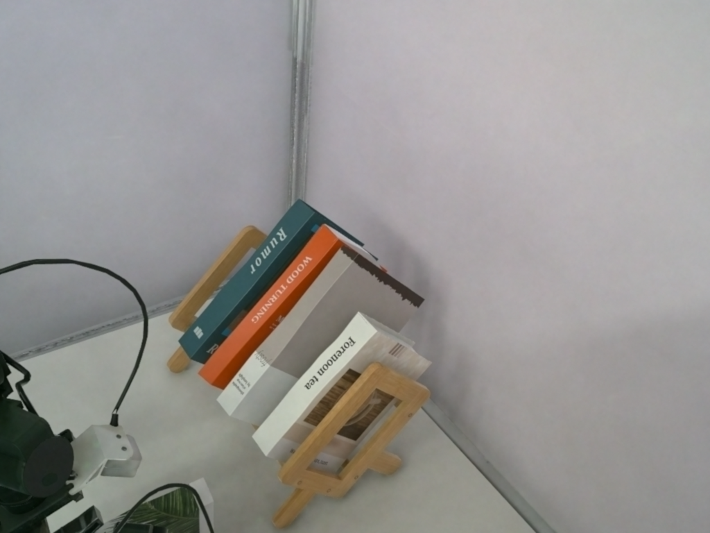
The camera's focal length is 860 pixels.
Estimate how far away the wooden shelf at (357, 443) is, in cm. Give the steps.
True span ≈ 27.5 cm
Opposite edges: (276, 527), (417, 382)
Apparent span = √((417 − 276)² + (527 − 382)²) = 202 px
Distance = focal length × true span / apparent span = 860 × 27.5 / 202 = 117.1 cm
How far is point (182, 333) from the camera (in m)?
1.465
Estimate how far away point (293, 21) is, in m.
1.382
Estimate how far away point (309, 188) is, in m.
1.564
